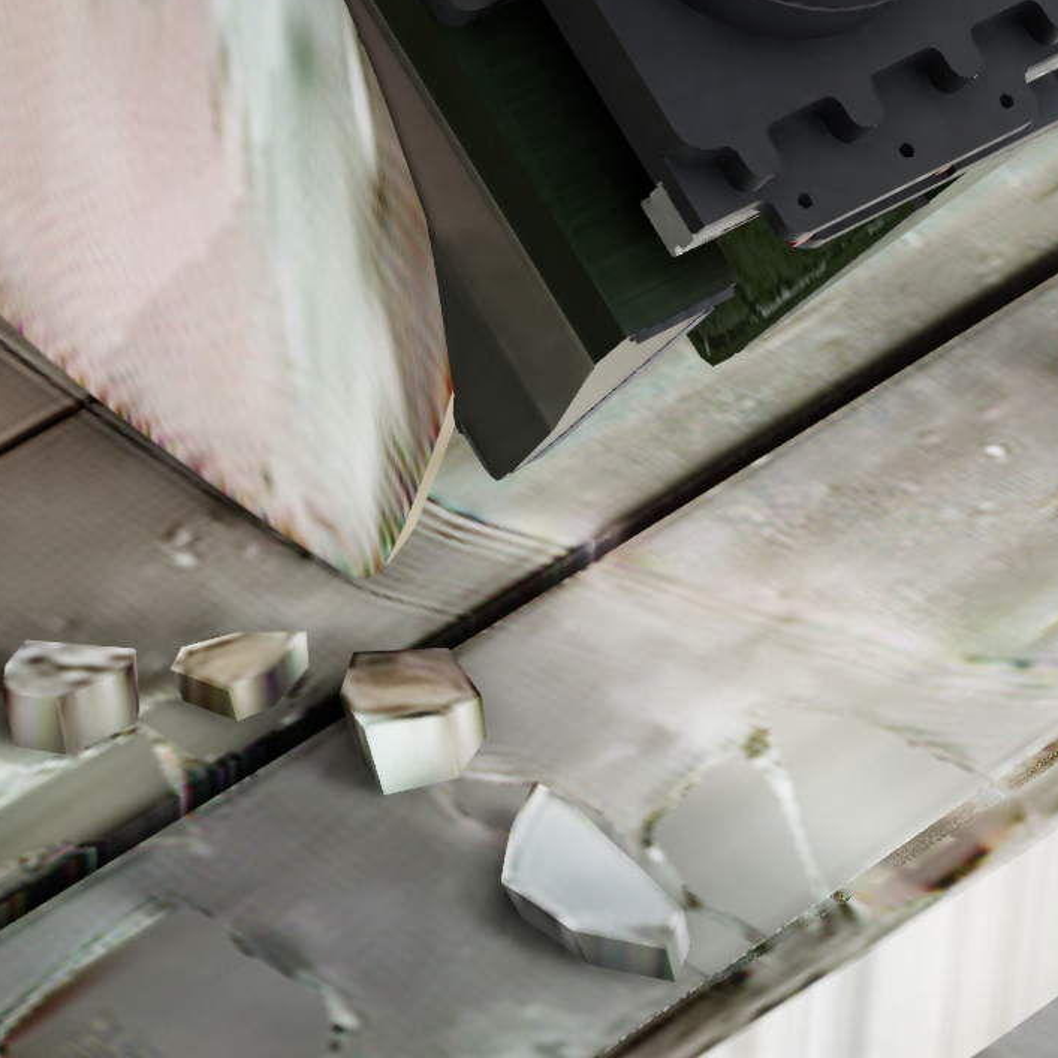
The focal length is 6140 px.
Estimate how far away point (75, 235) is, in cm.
108.5
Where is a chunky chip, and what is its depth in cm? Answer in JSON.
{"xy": [433, 729], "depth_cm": 101.4}
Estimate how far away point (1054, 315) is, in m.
1.140
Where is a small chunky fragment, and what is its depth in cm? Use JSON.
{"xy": [74, 681], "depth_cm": 101.9}
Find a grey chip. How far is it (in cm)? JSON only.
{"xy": [591, 900], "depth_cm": 98.5}
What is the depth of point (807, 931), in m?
0.993
